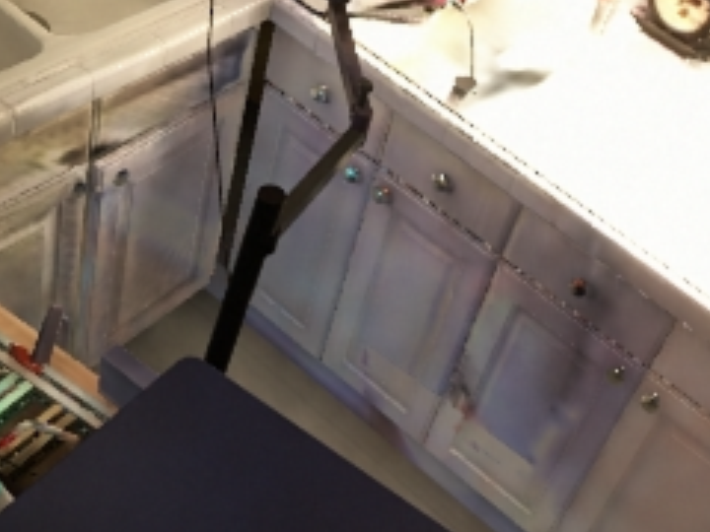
Prompt: Checking: how far is the spot at column 474, row 305 from my camera right now?
Response: 8.2 ft

Prompt: Range to the spot at column 178, row 441?
Response: 5.1 ft

Prompt: Need depth of the spot at column 99, row 181 from the camera.
Response: 7.8 ft

Prompt: I'm checking: the spot at column 36, row 146 further than 3 ft from the camera? (yes/no)
Response: Yes

Prompt: So which is further, the spot at column 400, row 288 or the spot at column 75, row 110?
Response: The spot at column 400, row 288

Prompt: What depth would a depth sensor at the camera report for the spot at column 415, row 161?
Response: 7.9 ft

Prompt: Estimate the real-world distance between the spot at column 75, row 110 and the spot at column 99, row 181.
Response: 0.6 ft

